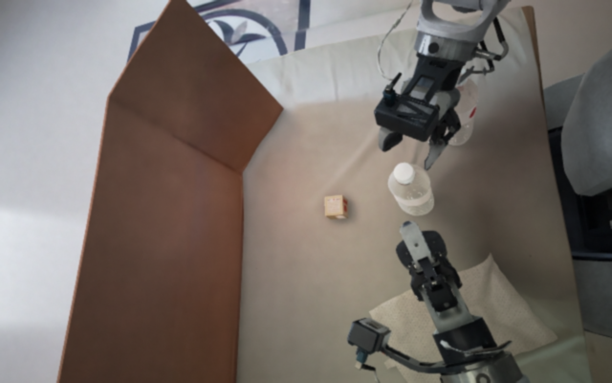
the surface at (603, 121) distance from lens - 422 millimeters
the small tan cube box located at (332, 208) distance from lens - 777 millimeters
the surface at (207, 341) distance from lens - 724 millimeters
